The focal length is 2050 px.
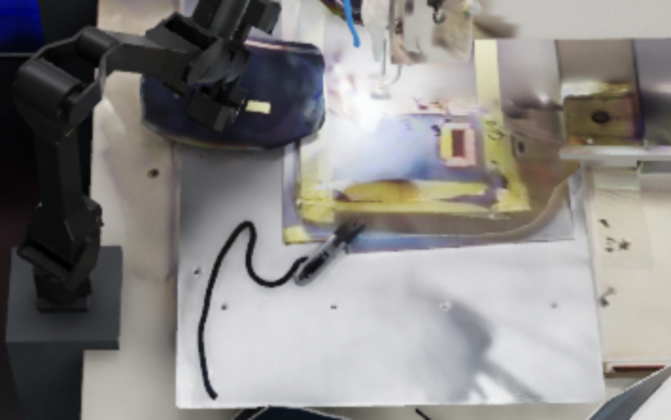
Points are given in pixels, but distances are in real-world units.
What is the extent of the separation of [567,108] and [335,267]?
38.4cm

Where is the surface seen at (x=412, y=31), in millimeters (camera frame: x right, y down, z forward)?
(95, -218, 2510)

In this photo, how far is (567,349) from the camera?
252.6 centimetres

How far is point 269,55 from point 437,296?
42.9 cm

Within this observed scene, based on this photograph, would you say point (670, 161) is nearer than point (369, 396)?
No

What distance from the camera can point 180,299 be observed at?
8.395 ft

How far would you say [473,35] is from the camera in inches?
101.42

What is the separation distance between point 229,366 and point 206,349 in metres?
0.037

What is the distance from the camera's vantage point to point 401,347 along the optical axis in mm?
2525

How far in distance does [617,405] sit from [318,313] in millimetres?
429

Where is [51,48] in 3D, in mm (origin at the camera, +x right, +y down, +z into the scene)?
(-318, -182, 2288)

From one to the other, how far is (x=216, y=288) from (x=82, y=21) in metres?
0.576

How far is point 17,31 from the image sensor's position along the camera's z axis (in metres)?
3.310

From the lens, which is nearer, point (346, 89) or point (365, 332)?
point (365, 332)

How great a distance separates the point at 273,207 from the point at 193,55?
271 millimetres

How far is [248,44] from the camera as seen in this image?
2774 mm

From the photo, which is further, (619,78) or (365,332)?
(619,78)

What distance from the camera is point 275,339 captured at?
252.8 cm

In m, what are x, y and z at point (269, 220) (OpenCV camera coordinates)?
(-0.085, 0.013, 2.627)

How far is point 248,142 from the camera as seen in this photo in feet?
8.785

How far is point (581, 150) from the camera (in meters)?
2.634
